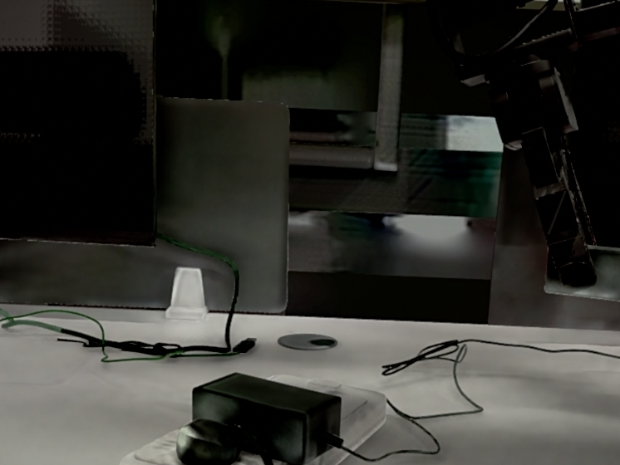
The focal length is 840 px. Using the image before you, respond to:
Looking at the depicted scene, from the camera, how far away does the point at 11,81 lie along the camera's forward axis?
2.967ft

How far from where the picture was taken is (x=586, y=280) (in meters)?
0.633

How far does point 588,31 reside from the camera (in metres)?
0.637

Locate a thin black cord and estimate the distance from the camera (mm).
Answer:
[322,437], 529 mm

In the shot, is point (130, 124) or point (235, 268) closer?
point (130, 124)

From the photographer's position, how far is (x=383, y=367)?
0.834 m

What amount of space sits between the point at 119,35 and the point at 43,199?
191 mm

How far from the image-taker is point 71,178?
2.983 feet

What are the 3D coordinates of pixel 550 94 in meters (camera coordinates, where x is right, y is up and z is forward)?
(0.181, 0.104, 0.631)

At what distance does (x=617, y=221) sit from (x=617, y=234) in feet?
0.046

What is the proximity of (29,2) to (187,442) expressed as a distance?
569mm

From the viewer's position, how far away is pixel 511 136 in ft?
2.111

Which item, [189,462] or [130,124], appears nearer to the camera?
[189,462]

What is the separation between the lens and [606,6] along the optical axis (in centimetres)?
63.1

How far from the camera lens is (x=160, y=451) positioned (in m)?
0.537

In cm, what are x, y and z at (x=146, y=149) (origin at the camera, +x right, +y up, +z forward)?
(-17.1, 8.7, 90.2)

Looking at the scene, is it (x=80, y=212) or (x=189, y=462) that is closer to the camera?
(x=189, y=462)

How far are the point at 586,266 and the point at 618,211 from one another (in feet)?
0.876
